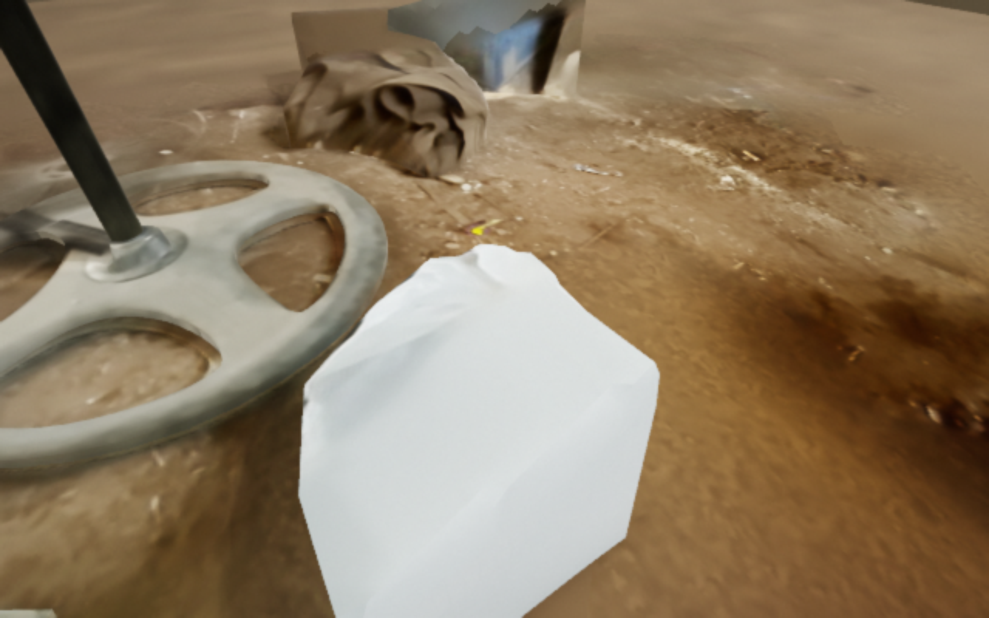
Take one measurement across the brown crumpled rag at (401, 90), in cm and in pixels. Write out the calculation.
Real span ≈ 27.9 cm
Opposite edges: (299, 81), (485, 99)
Span in pixels = √((485 - 299)² + (99 - 81)²) = 187 px
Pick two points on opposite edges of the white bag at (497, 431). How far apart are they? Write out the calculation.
Real span ≈ 18.2 cm
Opposite edges: (301, 431), (650, 431)
Span in pixels = 650 - 301 = 349 px
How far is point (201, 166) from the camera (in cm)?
72.4
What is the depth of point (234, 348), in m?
0.458
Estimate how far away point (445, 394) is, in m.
0.284
